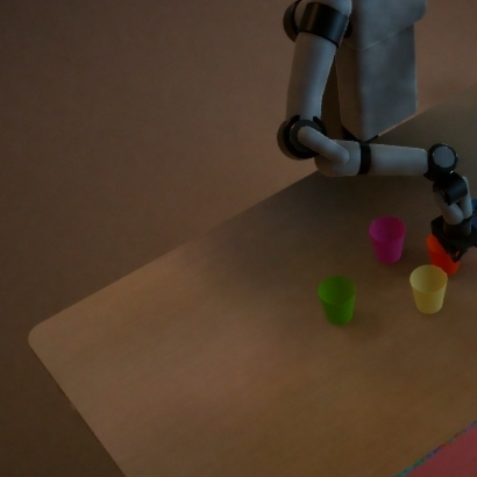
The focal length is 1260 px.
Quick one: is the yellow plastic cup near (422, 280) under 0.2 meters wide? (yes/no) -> Yes.
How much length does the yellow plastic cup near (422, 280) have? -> Around 0.10 meters long.
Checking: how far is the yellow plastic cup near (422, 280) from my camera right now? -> Estimated at 2.68 meters.
